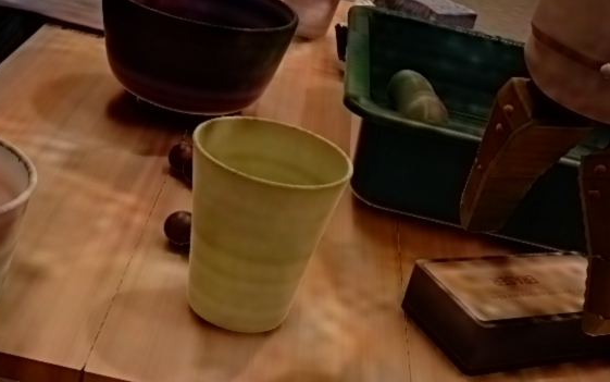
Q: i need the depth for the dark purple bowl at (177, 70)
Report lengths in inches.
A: About 25.6 in.
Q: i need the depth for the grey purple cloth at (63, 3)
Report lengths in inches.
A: About 33.8 in.
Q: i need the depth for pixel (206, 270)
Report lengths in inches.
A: About 18.5 in.
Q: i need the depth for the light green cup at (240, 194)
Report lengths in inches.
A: About 17.2 in.
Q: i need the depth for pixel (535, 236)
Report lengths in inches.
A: About 25.2 in.
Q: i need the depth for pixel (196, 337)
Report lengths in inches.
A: About 18.5 in.
